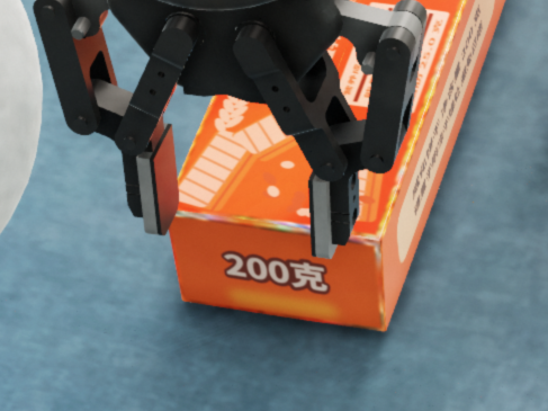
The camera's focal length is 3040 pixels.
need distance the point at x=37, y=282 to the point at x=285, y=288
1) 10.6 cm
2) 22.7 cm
1)
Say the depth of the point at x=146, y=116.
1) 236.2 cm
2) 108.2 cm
2)
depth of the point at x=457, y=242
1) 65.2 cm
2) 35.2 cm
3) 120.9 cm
3)
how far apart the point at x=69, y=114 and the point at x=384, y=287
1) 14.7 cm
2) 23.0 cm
1)
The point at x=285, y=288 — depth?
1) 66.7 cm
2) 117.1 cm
2)
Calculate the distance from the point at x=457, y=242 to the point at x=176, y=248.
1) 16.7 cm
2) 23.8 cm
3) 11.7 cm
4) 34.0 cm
3)
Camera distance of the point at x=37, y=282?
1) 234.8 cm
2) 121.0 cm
2)
